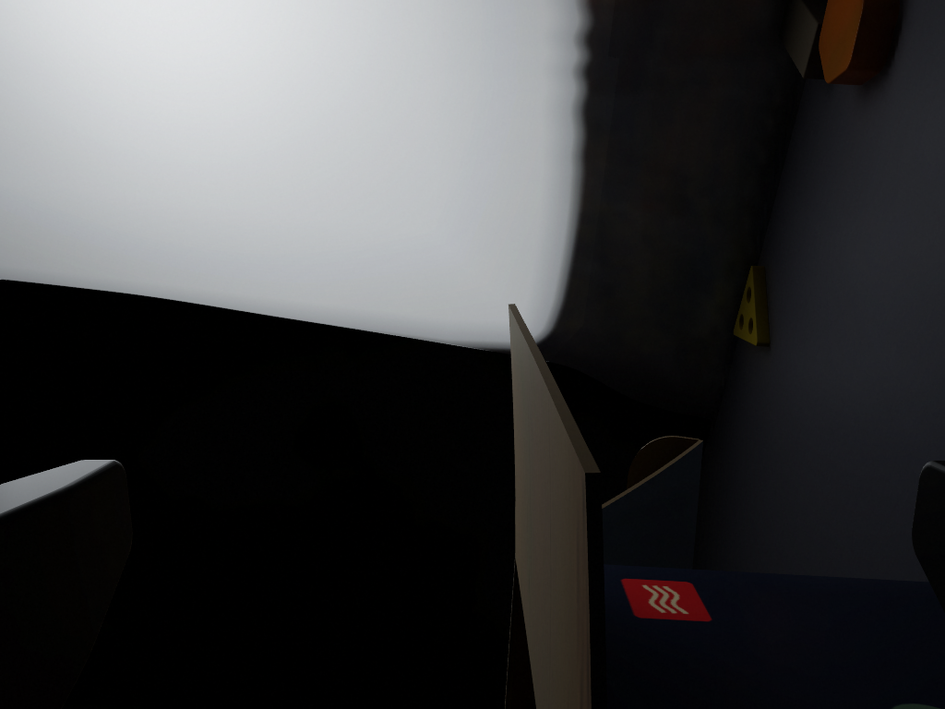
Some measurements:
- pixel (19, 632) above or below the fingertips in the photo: below
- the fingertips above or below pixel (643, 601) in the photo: above
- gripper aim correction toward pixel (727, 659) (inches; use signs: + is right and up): 1.7, -2.4
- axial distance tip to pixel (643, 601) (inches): 3.4
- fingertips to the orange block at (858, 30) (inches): 14.7
